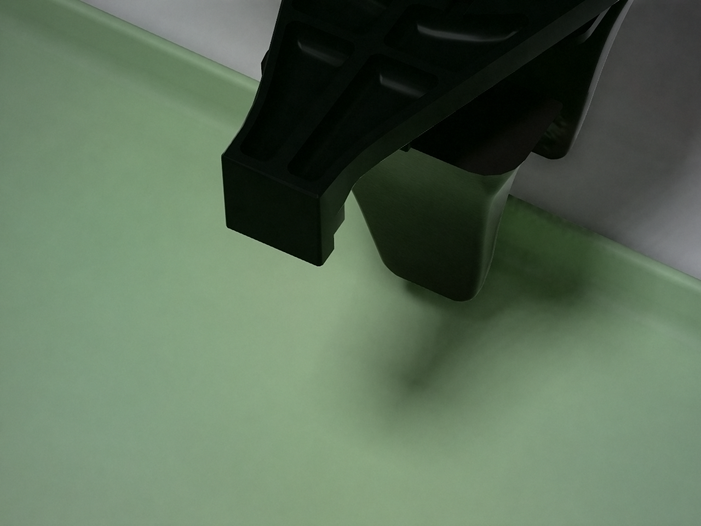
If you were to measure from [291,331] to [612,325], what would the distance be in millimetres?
68

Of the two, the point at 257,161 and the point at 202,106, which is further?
the point at 202,106

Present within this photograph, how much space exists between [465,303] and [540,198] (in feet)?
0.117

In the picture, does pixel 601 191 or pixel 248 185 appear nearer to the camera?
pixel 248 185

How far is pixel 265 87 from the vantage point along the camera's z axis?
0.506 metres

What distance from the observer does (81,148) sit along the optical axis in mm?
634

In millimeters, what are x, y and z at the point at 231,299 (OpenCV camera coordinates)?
(-25, 8, 609)

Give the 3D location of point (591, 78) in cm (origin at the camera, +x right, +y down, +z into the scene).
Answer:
(5.0, -3.8, 59.4)

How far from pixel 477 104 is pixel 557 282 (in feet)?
0.286

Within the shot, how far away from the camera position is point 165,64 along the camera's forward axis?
638 mm

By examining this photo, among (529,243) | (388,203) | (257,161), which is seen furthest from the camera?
(529,243)

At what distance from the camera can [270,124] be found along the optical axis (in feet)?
1.659

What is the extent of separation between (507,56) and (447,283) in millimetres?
87

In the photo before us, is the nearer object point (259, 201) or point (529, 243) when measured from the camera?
point (259, 201)

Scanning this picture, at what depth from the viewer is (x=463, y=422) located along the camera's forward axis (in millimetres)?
591

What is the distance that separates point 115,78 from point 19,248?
0.170 ft

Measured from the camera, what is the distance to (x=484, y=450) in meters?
0.587

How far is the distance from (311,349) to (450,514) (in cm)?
5.0

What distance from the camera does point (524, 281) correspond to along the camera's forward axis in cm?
61.3

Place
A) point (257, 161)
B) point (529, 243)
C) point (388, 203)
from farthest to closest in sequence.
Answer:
point (529, 243)
point (388, 203)
point (257, 161)

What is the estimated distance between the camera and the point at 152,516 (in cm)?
57.6

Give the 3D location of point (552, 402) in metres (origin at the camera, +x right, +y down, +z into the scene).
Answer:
(0.042, 0.029, 0.594)

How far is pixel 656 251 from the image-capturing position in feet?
2.040
